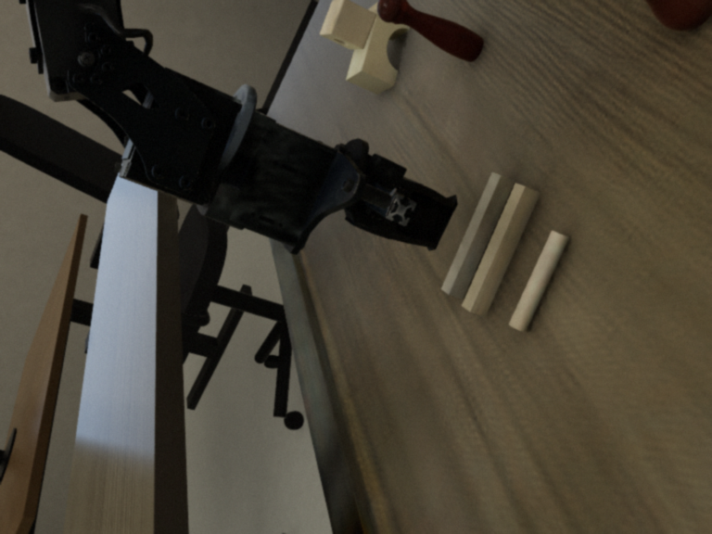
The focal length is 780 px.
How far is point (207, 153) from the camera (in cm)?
31.5
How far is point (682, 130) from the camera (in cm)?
31.6
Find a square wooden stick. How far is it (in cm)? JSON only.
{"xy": [500, 192], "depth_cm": 41.1}
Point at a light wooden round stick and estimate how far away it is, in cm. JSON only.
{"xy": [529, 302], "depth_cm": 36.0}
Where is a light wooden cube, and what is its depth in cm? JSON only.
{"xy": [352, 32], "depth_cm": 59.3}
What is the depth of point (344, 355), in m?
0.536
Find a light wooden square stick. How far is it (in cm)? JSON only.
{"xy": [494, 267], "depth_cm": 39.2}
